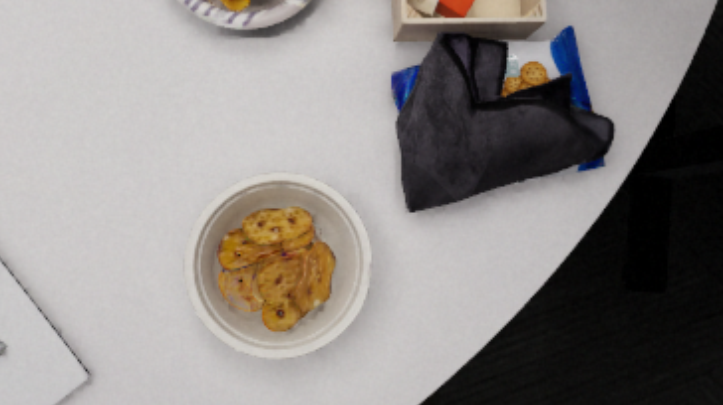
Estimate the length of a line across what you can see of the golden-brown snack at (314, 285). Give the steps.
True span ≈ 6.0 cm
Edge pixels: (307, 311), (326, 244)
Apparent span = √((326 − 307)² + (311 − 244)²) = 70 px
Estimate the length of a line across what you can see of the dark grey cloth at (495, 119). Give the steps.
True span ≈ 14.0 cm
Edge pixels: (471, 35), (514, 182)
Apparent span = √((514 − 471)² + (182 − 35)²) = 153 px
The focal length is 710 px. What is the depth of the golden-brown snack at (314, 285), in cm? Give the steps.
Distance from the camera = focal length × true span ÷ apparent span = 710 × 6.0 ÷ 70 = 60.9 cm
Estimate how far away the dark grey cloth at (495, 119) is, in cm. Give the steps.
Distance from the camera = focal length × true span ÷ apparent span = 710 × 14.0 ÷ 153 = 65.0 cm
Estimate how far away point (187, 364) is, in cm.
63.1
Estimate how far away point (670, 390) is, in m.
1.494
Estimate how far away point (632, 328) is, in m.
1.493
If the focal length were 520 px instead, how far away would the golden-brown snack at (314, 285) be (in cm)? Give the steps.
Distance from the camera = focal length × true span ÷ apparent span = 520 × 6.0 ÷ 70 = 44.6 cm
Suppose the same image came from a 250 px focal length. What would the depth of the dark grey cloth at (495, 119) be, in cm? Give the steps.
Distance from the camera = focal length × true span ÷ apparent span = 250 × 14.0 ÷ 153 = 22.9 cm
